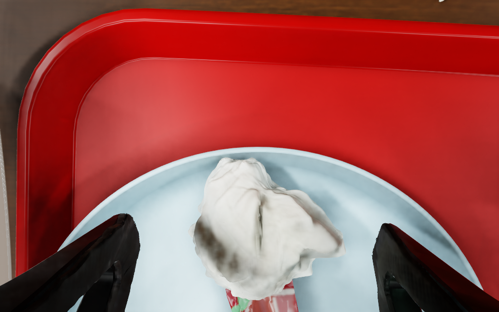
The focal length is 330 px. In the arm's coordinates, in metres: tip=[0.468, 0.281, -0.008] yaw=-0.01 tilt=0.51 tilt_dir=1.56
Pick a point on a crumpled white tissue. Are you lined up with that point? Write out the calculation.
Crumpled white tissue: at (262, 247)
Going straight down, the gripper lands at: (254, 229)
Offset right in the image: about 0.003 m
Offset up in the image: about -0.006 m
Image right, in the arm's axes = (cos(yaw), sin(yaw)) = (cos(-0.01), sin(-0.01)) = (1.000, -0.010)
Image up, in the arm's axes = (-sin(yaw), cos(yaw)) = (0.010, 1.000)
Move = offset right * image right + offset up * image up = 0.003 * (1.000, -0.010) + (-0.006) * (0.010, 1.000) = (0.003, -0.006) m
Goal = tip + move = (0.468, 0.281) + (0.003, -0.006) = (0.471, 0.275) m
Length of the move = sqrt(0.003^2 + (-0.006)^2) = 0.007 m
Lined up (within 0.02 m)? 0.007 < 0.02, so yes
